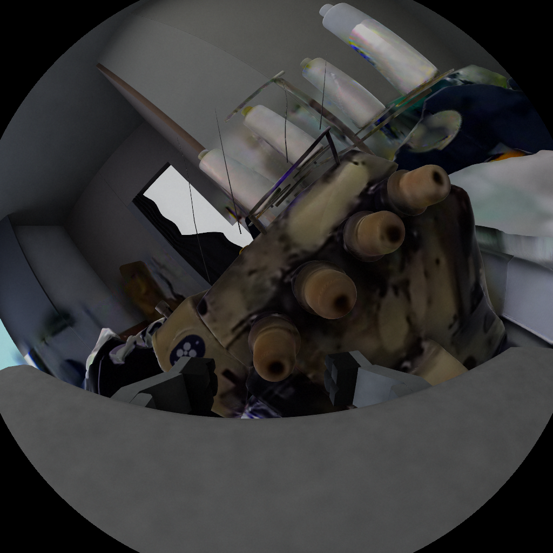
Operator: please estimate depth for the tapered cylinder near (274, 330)
A rough figure will do.
Robot: Maybe 0.10m.
Operator: Which one is more in the foreground, the spot at (199, 323) or the thread stand near (427, 90)?
Robot: Looks like the spot at (199, 323).
Operator: Tell me: the spot at (478, 294) or the spot at (407, 137), which is nearer the camera?
Robot: the spot at (478, 294)
Operator: Tell me if the spot at (498, 212) is farther away than the spot at (339, 212). Answer yes or no.
Robot: yes
Operator: Which one is farther, camera-wise: the spot at (355, 81) or the spot at (430, 160)?
Robot: The spot at (430, 160) sits farther back.
